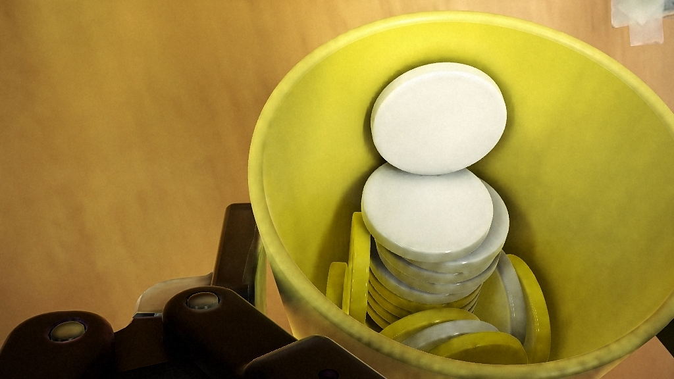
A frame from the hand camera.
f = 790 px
**Question:** Assess if the surface at column 402, row 368 is at a larger distance from the camera than the yellow disc at column 542, row 345. (yes/no)
**Answer:** No.

**Question:** From where this photo was taken, how far away is the surface at column 318, row 164, in m? Reply in plain English.
**Answer:** The surface at column 318, row 164 has a depth from the camera of 0.16 m.

**Question:** Farther one, the white disc at column 397, row 200 or the surface at column 341, row 368? Reply in plain English.
**Answer:** Between the surface at column 341, row 368 and the white disc at column 397, row 200, the one that lies farther from the camera is the white disc at column 397, row 200.

**Question:** Next, the distance between the white disc at column 397, row 200 and the yellow disc at column 542, row 345. Give it in m. Reply in plain English.
**Answer:** The white disc at column 397, row 200 and the yellow disc at column 542, row 345 sit about 0.05 m from each other.

**Question:** Compute the norm of the vector from the surface at column 465, row 243 to the surface at column 309, row 104. Give it in m. Reply in plain English.
**Answer:** In the real scene, the surface at column 465, row 243 and the surface at column 309, row 104 are separated by 0.04 m, point to point.

**Question:** Where along the depth axis is the surface at column 101, row 338, counting from the camera, in m? Reply in plain English.
**Answer:** The surface at column 101, row 338 appears at a camera distance of 0.11 m.

